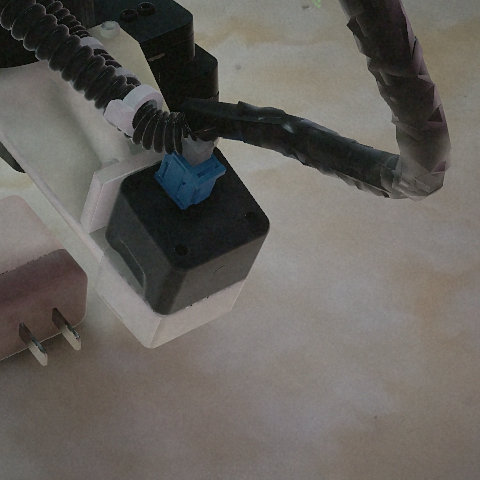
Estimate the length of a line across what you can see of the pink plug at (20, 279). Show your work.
Real size ≈ 5.4 cm
Opposite edges: (19, 351), (22, 198)
Size in pixels = √((22 - 19)² + (351 - 198)²) = 153 px
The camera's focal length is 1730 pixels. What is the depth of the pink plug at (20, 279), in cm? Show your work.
Distance = focal length · real size / size in pixels = 1730 · 5.4 / 153 = 61.1 cm
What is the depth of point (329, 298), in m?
0.604
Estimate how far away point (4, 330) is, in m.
0.561
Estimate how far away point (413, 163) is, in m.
0.335
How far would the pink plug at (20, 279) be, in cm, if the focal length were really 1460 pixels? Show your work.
Distance = focal length · real size / size in pixels = 1460 · 5.4 / 153 = 51.5 cm
